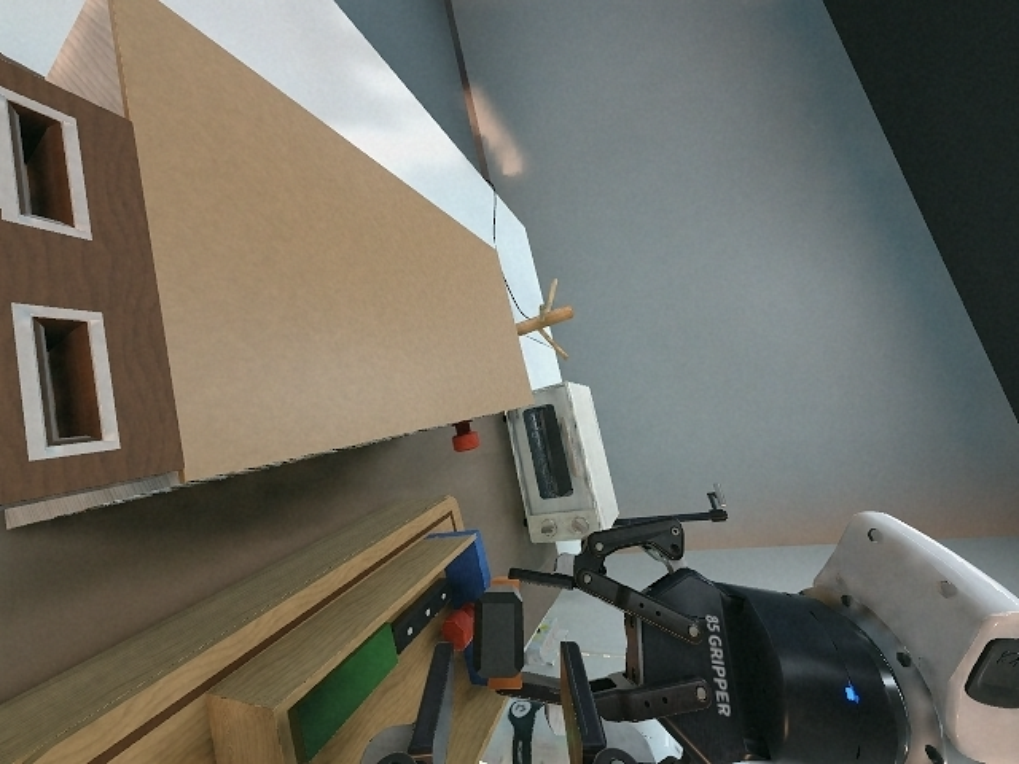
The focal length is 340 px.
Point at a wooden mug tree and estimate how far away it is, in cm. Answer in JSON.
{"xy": [526, 325], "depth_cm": 61.6}
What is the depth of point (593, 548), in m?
0.200
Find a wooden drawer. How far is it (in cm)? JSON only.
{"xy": [153, 648], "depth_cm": 23.1}
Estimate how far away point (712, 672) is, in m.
0.173
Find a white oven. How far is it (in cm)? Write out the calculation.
Position in the image: (573, 484)
Endpoints: (540, 388), (576, 539)
Apparent span = √((576 - 540)² + (539 - 388)²) = 155 px
Physical span ≈ 35.9 cm
Depth = focal length · physical span / apparent span = 340 · 35.9 / 155 = 78.7 cm
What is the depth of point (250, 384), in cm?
15.4
